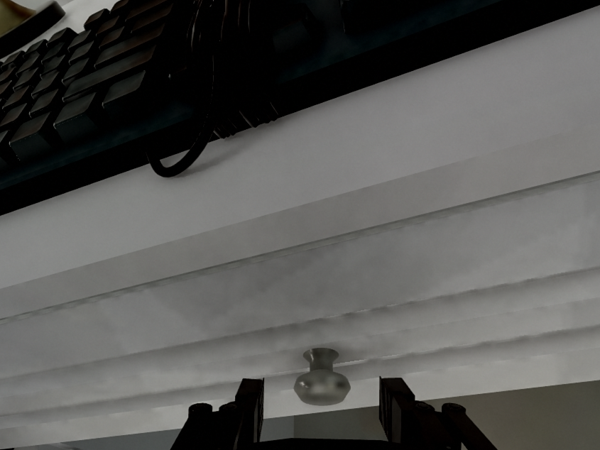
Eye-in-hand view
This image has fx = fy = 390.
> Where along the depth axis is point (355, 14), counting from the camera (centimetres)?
11.5 cm
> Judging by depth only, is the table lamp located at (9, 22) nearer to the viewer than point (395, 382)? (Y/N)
N
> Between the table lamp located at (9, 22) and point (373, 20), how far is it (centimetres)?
56.4 cm
